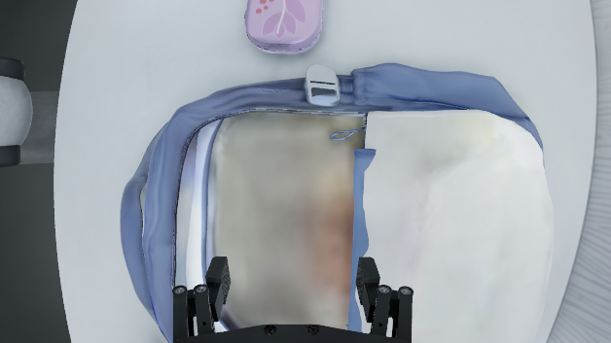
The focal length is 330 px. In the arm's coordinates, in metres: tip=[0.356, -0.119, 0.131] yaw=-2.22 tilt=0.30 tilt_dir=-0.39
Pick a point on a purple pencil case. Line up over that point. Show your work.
Purple pencil case: at (294, 11)
Spot straight below the gripper: (309, 211)
Offset right in the picture ≈ -0.013 m
Offset up in the picture ≈ 0.210 m
Picture right, in the arm's axes = (cos(yaw), sin(yaw)) = (cos(-2.22), sin(-2.22)) = (-0.605, -0.797)
Picture up, in the arm's axes = (-sin(yaw), cos(yaw)) = (0.797, -0.605)
Move = offset right × picture right + offset up × picture up = -0.013 × (-0.605, -0.797) + 0.210 × (0.797, -0.605) = (0.175, -0.117) m
Target = tip + move = (0.356, -0.119) + (0.175, -0.117) = (0.531, -0.236) m
Length of the move = √(0.175² + (-0.117)²) = 0.211 m
Lined up already (within 0.02 m)? 0.211 ≥ 0.02, so no
